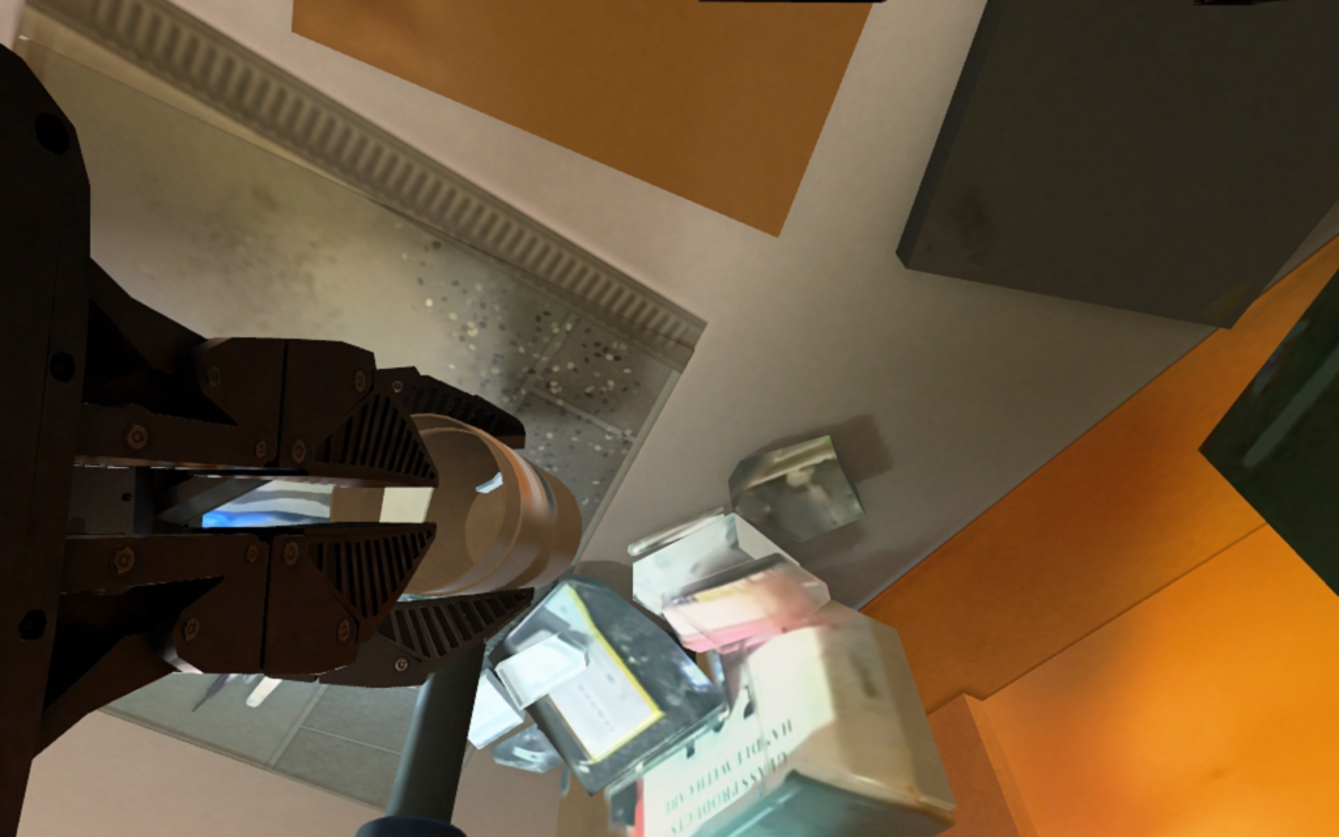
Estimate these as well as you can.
Planning a pinch grasp on the shiny gray block at pixel (766,483): how wide is it?
A) 2.5in
B) 9.9in
C) 5.0in
D) 19.6in
A
Could you tell me how far apart the small white block at pixel (560,649) and the thin silvery rod at pixel (671,534) really are?
A) 4.3in
B) 0.8in
C) 2.5in
D) 1.4in
A
distance from camera to the small white block at pixel (560,649)?
A) 77.9in
B) 17.9in
C) 8.6in
D) 37.3in
B
